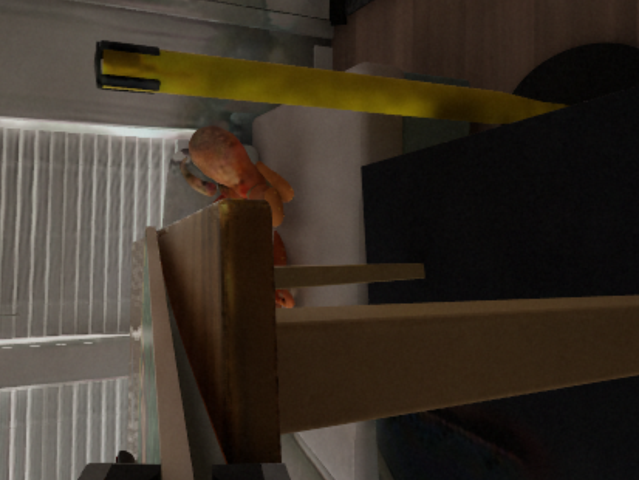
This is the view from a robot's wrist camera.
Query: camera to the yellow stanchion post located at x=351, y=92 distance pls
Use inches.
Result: 24.7in
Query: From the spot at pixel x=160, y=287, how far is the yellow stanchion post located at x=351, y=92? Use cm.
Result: 57.0cm
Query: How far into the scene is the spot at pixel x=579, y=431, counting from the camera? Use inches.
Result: 21.7in
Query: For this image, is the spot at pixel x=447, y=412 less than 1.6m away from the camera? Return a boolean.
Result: True
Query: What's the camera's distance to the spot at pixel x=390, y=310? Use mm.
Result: 188mm
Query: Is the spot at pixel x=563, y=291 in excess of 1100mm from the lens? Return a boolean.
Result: False
